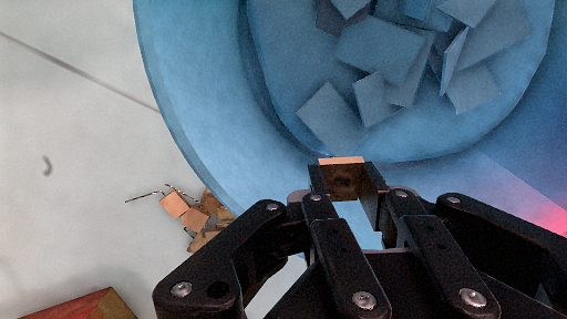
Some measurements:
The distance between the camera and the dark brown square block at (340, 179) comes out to 16.5 cm.
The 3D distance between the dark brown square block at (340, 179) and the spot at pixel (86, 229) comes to 31.8 cm.
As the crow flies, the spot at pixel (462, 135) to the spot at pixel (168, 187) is 29.0 cm.
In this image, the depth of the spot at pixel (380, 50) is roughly 22.3 cm.
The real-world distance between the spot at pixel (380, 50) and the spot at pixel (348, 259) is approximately 18.5 cm.
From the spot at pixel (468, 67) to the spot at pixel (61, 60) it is 34.9 cm.
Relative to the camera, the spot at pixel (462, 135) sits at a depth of 26.5 cm.
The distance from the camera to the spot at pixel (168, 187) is 32.3 cm.
